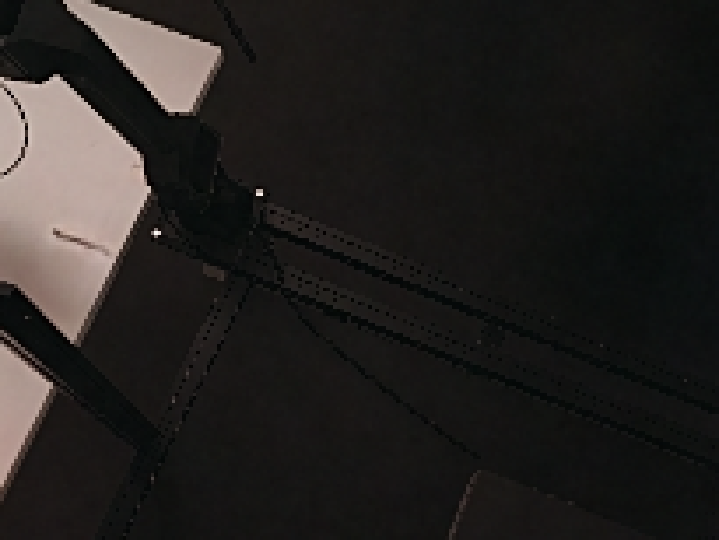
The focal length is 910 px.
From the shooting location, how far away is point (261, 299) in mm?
1223

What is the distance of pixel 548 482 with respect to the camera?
1.135 meters

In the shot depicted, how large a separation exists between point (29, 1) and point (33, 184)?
1.435 feet

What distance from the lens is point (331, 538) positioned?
111.0 centimetres

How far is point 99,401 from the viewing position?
3.013 feet

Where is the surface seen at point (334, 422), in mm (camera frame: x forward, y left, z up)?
(1163, 24, -198)

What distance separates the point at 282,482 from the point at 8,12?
59.5 centimetres

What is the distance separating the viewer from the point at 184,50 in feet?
4.428

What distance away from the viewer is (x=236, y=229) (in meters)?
1.192

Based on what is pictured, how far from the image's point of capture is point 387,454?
114.8 cm

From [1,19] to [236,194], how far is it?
349mm

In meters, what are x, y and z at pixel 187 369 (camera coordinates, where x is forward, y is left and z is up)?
(1.194, 0.210, -0.132)

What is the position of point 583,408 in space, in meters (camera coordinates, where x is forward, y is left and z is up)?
(1.146, -0.296, -0.182)

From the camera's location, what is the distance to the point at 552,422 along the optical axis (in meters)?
1.163

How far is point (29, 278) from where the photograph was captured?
1223mm
